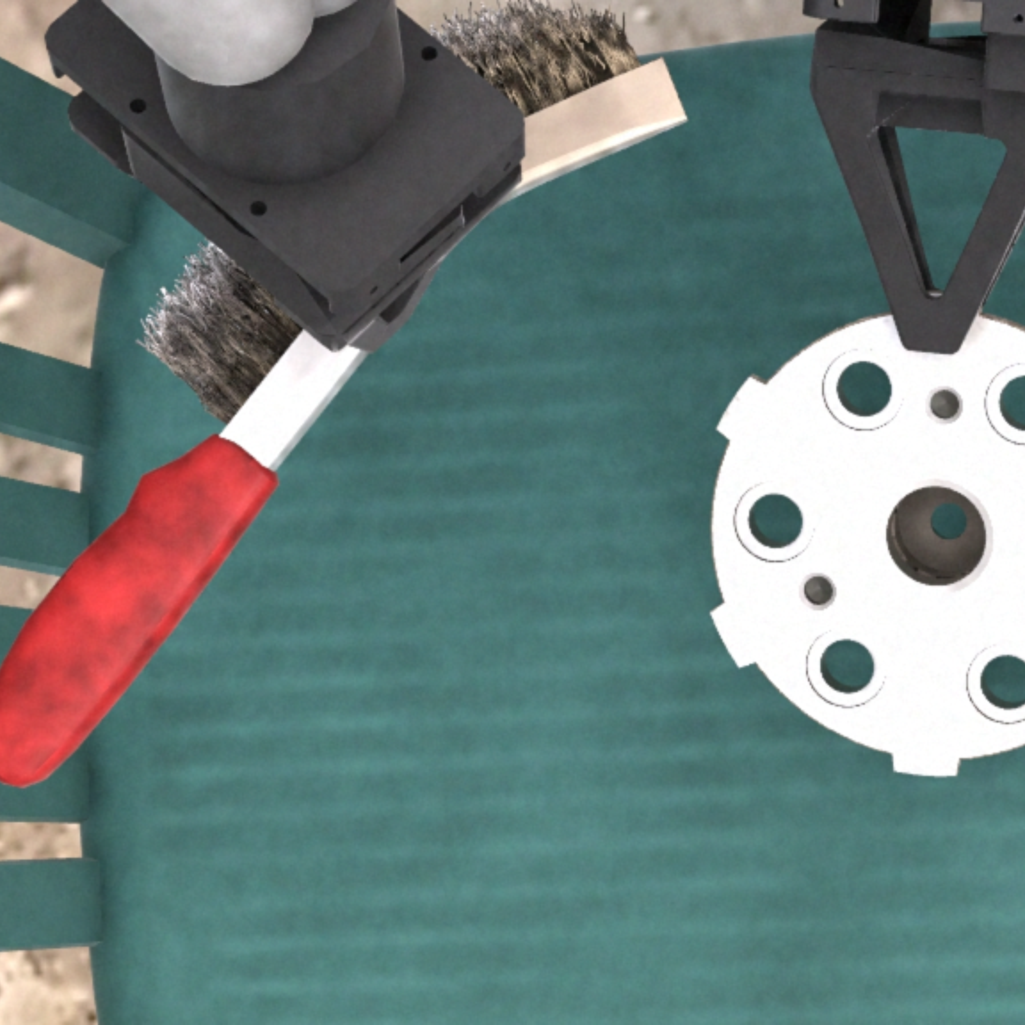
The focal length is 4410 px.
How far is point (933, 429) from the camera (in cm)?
115.7
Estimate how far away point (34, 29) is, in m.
1.75
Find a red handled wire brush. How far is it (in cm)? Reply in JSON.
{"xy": [177, 559], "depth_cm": 112.4}
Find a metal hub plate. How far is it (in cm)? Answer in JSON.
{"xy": [984, 611], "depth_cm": 116.3}
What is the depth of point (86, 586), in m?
1.13
